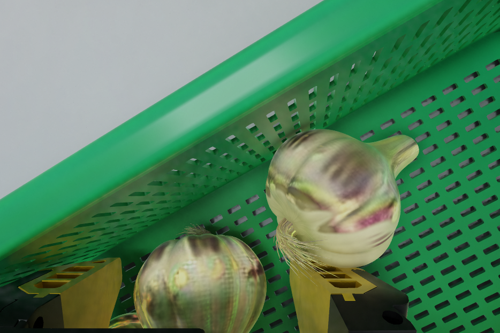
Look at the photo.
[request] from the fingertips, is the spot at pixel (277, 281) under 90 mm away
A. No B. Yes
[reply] B. Yes
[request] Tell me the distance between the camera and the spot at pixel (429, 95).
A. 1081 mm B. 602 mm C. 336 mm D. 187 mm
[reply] D. 187 mm
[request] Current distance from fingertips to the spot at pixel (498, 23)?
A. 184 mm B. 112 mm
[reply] A. 184 mm
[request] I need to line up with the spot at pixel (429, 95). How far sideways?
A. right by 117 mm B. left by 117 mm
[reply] A. right by 117 mm
